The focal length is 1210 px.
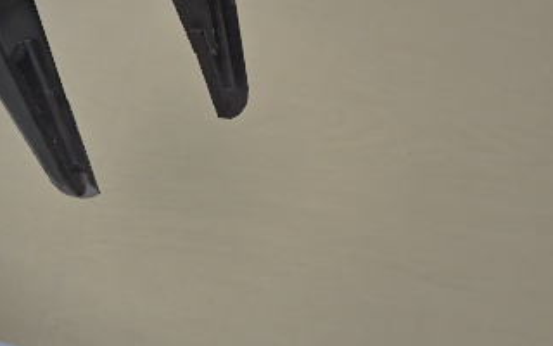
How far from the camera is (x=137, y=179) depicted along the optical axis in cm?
86.1

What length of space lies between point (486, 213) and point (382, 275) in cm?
9.4

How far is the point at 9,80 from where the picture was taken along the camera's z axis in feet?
1.137

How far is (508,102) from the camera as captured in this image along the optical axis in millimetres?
929

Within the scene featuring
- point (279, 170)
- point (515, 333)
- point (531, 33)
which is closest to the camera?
point (515, 333)

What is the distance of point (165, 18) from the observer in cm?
96.8

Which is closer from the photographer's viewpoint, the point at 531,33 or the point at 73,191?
the point at 73,191

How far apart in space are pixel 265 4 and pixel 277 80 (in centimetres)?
8.6

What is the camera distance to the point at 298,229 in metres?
0.841

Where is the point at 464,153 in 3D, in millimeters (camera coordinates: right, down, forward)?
(137, -15, 894)

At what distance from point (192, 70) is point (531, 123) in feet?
0.848

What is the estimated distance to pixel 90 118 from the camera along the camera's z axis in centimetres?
89.5

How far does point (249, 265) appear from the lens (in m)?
0.820

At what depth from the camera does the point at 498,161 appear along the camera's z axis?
0.891 metres

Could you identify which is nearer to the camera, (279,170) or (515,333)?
(515,333)

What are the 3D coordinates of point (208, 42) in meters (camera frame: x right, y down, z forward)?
(-0.022, -0.042, 0.391)

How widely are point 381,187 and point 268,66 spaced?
0.142 meters

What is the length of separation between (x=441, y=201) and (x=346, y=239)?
77 mm

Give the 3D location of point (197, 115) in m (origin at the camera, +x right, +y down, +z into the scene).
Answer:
(-0.059, -0.043, 0.904)

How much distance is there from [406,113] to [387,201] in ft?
0.286

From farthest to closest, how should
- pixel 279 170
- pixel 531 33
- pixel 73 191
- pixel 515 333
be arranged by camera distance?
1. pixel 531 33
2. pixel 279 170
3. pixel 515 333
4. pixel 73 191

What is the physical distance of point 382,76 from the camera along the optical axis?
939mm
